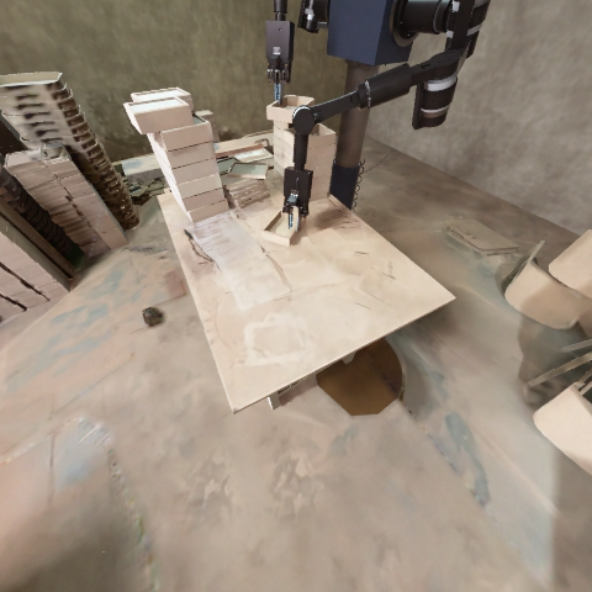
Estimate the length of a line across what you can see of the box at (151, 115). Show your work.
Actual span: about 19.6 cm
Opposite edges: (129, 119), (190, 110)
Apparent span = sqrt((190 - 129)^2 + (119 - 110)^2) = 62 px
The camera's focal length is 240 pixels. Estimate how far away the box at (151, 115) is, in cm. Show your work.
Depth = focal length * actual span / apparent span = 240 * 19.6 / 62 = 75.9 cm
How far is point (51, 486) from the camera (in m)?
1.081
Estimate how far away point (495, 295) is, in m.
1.796
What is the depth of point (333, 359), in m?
0.656
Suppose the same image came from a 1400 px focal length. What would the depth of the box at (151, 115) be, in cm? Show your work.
Depth = focal length * actual span / apparent span = 1400 * 19.6 / 62 = 442.6 cm
